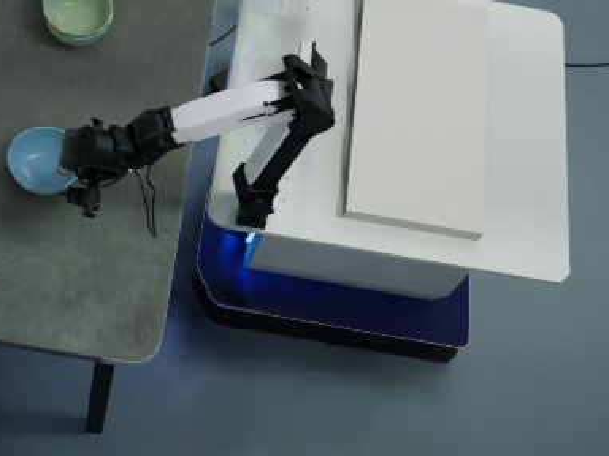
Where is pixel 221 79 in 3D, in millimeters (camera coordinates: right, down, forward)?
(-238, -424, 2942)

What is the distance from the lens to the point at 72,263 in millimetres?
1827

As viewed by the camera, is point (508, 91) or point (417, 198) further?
point (508, 91)

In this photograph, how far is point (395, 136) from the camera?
205.2cm

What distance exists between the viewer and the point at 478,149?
2.076 metres

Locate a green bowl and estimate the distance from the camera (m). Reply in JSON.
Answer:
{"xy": [83, 41], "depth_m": 1.988}

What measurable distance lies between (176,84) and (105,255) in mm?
403

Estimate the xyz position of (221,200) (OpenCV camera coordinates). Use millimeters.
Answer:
(-158, -53, 1953)

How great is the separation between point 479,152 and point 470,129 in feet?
0.185

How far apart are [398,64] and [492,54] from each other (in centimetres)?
23.7

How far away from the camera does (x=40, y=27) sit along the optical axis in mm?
2032

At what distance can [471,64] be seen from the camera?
217.0cm

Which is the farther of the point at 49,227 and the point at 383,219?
the point at 383,219

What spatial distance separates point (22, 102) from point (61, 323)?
1.500 feet

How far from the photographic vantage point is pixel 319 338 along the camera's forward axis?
263.9 centimetres

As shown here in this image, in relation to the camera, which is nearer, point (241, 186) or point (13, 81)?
point (241, 186)

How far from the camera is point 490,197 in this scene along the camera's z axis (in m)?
2.071

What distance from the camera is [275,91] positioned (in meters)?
1.575
